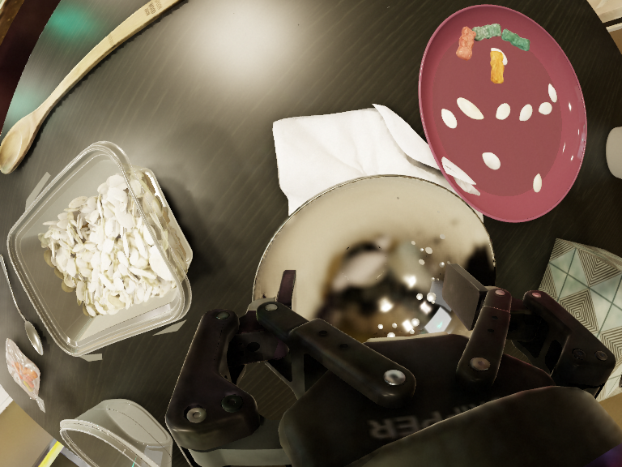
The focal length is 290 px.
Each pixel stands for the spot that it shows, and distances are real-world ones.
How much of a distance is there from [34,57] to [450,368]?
17.27 inches

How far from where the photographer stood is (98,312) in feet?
0.751

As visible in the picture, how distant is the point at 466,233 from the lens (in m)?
0.139

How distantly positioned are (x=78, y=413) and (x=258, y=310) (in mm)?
524

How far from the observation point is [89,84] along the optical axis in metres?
0.194

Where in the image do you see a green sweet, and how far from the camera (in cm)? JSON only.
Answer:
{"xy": [487, 34], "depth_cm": 17.1}

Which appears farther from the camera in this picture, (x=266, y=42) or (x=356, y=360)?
(x=266, y=42)

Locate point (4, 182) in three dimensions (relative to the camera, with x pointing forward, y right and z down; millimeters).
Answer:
(218, -385, -65)

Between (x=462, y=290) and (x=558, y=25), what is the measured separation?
0.991ft

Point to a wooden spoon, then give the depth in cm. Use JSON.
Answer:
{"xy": [9, 155], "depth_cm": 20.2}

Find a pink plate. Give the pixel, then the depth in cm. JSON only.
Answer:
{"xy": [561, 138], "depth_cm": 19.9}

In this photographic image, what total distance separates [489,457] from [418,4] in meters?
0.272

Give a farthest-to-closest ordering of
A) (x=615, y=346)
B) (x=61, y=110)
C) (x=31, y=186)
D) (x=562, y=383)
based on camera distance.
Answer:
(x=31, y=186) > (x=61, y=110) > (x=615, y=346) > (x=562, y=383)

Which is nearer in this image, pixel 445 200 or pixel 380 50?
pixel 445 200

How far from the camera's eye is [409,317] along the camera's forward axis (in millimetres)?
178

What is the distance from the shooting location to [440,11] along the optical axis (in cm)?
17.7

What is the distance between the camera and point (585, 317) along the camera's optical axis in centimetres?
16.9

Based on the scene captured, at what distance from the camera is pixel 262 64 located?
19.5 cm

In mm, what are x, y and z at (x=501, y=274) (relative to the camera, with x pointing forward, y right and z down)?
(239, 184, 39)

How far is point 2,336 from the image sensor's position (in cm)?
29.1
